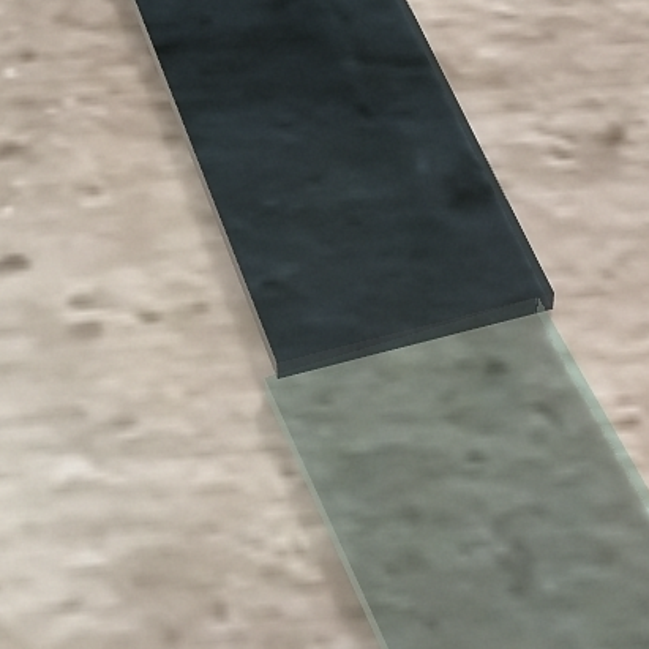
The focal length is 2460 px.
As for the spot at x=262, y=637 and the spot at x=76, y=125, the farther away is the spot at x=76, y=125.
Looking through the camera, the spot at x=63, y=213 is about 433 mm away.
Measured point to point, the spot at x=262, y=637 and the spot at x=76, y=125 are 119 mm apart.
